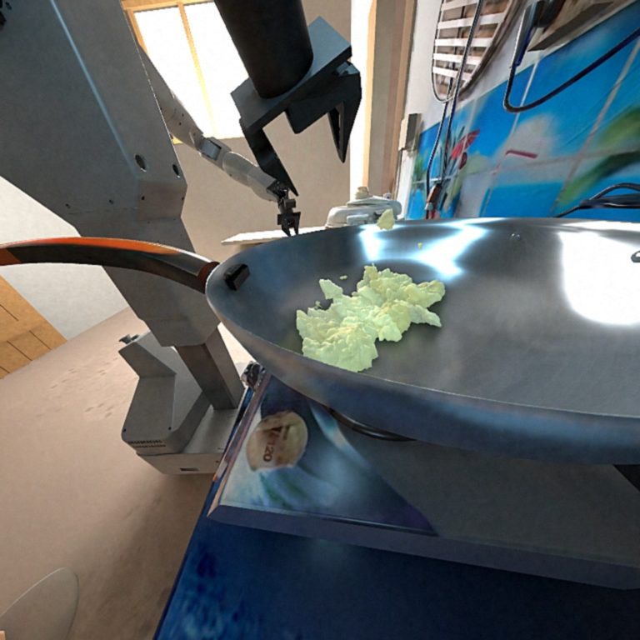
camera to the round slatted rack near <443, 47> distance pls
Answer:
525 millimeters
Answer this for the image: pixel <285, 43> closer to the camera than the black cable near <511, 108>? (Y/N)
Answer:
Y
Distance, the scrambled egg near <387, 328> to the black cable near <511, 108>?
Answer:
412 millimeters
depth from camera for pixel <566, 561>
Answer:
124 millimeters
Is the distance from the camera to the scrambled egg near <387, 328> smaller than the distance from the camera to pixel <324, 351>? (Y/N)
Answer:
N
